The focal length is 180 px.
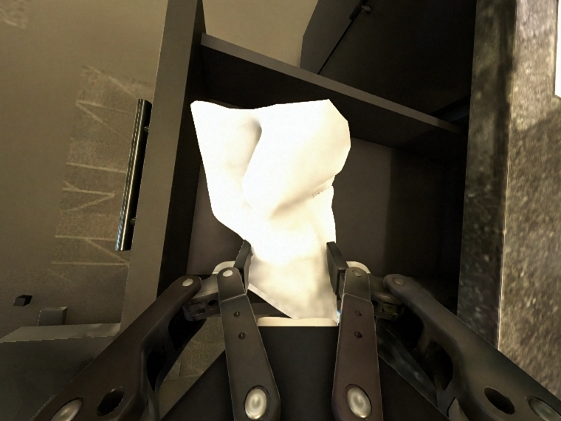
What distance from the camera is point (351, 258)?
313 millimetres

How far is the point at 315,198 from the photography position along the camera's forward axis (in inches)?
4.90

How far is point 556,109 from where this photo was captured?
0.693 ft

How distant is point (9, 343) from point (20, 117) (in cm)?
83.6

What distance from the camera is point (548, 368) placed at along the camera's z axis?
7.86 inches

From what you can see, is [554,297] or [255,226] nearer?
[255,226]

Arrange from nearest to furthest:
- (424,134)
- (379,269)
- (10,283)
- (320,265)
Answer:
(320,265)
(424,134)
(379,269)
(10,283)

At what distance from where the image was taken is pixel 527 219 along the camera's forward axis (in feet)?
0.63

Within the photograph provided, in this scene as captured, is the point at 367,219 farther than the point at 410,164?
No

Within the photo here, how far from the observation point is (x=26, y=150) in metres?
0.70

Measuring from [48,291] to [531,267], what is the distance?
1.36 metres

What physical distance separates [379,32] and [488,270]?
520mm

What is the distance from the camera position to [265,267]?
0.375 ft

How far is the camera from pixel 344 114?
25.4 cm

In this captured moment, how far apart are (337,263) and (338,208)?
8.38 inches

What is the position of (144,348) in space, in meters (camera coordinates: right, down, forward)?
(-0.048, 0.048, 0.062)

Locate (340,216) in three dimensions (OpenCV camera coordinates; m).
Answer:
(0.105, 0.010, 0.307)
